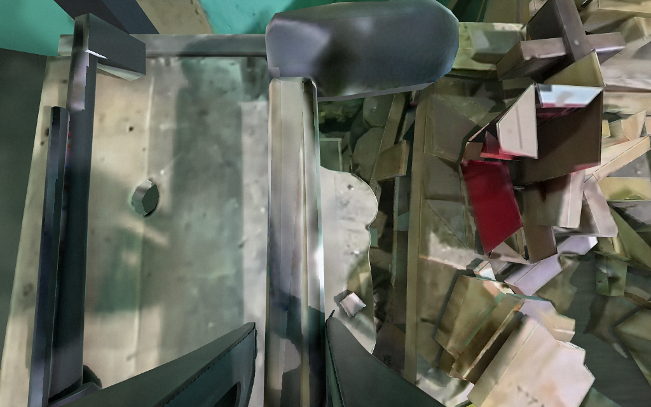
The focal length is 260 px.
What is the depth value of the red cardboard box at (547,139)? Roughly 229 millimeters.
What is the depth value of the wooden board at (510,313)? Roughly 195 millimeters.
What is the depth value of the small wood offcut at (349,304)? Roughly 261 millimeters.
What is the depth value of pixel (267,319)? Roughly 81 millimeters.
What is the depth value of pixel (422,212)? Roughly 268 millimeters.
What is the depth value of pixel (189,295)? Roughly 132 millimeters.
